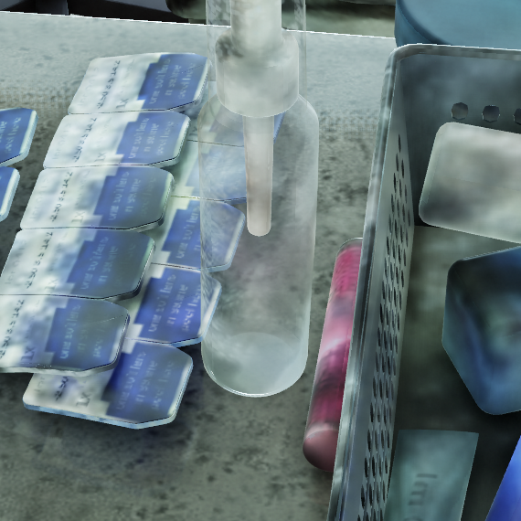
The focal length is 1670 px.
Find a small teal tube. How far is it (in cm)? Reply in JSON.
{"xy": [430, 460], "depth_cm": 42.0}
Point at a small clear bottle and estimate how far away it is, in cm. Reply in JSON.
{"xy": [271, 273], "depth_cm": 41.6}
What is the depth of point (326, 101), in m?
0.548
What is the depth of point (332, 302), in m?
0.459
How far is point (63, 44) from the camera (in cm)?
58.0
